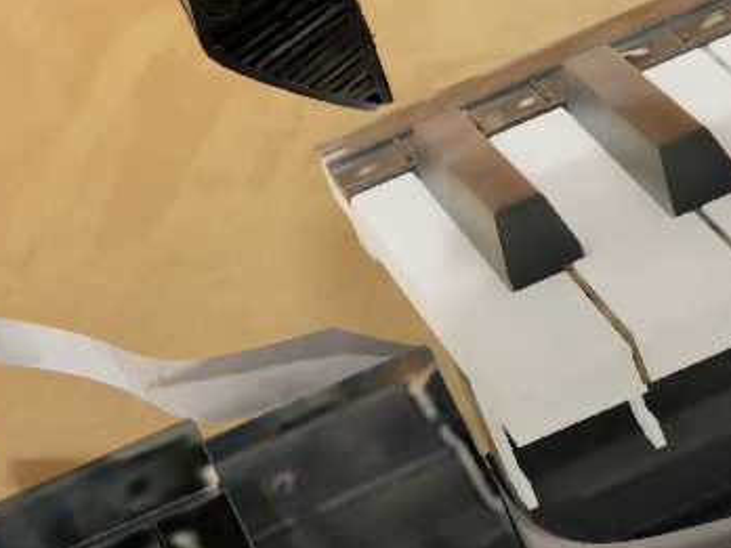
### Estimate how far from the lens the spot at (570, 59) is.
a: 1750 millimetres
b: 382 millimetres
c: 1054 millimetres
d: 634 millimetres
c

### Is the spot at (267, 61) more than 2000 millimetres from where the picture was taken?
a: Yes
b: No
b

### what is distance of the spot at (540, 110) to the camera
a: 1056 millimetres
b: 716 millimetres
a

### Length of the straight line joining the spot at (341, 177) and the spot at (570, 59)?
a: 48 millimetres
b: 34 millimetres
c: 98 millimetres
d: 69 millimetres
a

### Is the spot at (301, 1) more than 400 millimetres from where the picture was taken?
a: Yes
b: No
a

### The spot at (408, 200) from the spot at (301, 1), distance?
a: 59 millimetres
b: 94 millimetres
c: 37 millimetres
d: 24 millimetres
b

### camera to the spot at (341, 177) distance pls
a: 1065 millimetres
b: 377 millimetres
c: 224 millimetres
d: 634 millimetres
a

